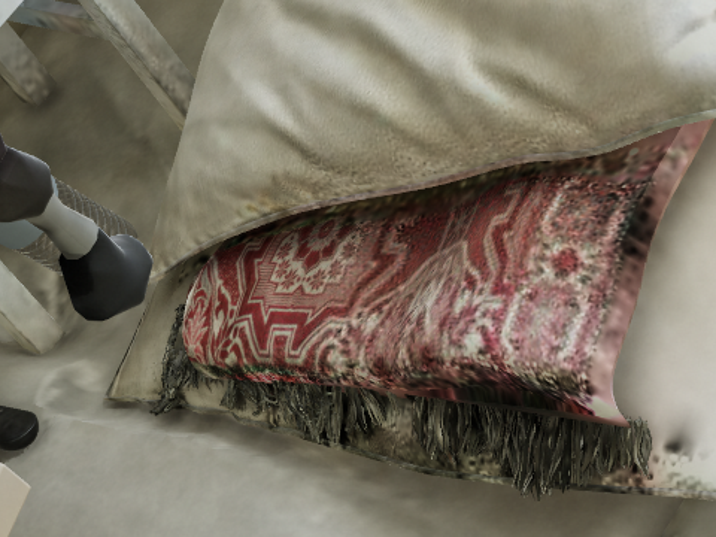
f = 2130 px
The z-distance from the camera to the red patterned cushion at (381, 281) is 5 feet.
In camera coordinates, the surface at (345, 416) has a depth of 5 feet.
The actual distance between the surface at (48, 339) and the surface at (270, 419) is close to 1 foot.
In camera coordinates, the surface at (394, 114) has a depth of 5 feet.
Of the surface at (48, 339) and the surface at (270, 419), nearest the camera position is the surface at (270, 419).
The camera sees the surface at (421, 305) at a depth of 5 feet.
